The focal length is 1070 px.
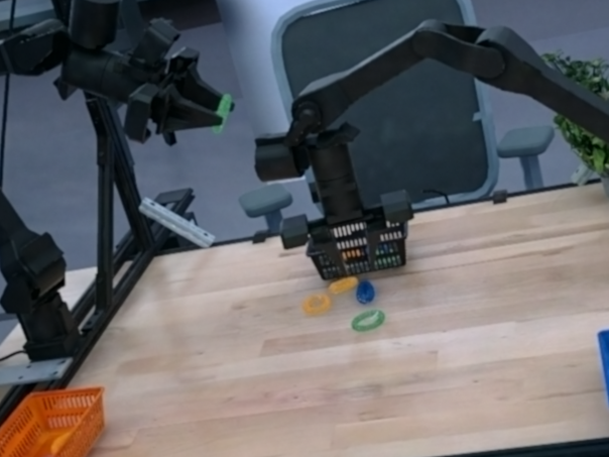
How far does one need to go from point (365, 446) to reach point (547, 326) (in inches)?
11.80

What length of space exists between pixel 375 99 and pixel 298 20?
262mm

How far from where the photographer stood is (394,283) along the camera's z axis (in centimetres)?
155.0

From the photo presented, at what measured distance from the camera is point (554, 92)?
1.300 meters

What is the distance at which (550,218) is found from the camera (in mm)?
1624

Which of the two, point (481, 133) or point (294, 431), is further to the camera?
point (481, 133)

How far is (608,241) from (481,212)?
259 mm

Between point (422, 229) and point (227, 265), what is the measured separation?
33.0 centimetres

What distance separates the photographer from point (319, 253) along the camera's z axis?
1577 mm

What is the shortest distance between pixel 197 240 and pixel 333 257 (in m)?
0.442

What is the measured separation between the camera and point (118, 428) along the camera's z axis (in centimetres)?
136.6

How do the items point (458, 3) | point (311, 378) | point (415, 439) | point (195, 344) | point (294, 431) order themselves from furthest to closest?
point (458, 3) > point (195, 344) > point (311, 378) > point (294, 431) > point (415, 439)

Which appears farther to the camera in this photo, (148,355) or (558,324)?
(148,355)

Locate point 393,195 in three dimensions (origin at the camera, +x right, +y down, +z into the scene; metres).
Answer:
(0.125, -0.047, 1.490)

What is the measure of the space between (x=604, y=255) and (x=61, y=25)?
783 millimetres

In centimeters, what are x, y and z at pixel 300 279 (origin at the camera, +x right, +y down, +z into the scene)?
(-0.5, 7.9, 164.7)

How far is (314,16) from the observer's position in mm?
2543

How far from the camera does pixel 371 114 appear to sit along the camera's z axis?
8.416ft

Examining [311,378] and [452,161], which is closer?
[311,378]

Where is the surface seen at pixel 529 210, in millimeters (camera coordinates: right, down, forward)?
(354, -29, 1671)

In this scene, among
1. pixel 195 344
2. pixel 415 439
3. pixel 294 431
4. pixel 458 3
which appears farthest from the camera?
pixel 458 3

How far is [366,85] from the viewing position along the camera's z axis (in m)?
1.376

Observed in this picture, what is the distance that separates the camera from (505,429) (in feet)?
3.777
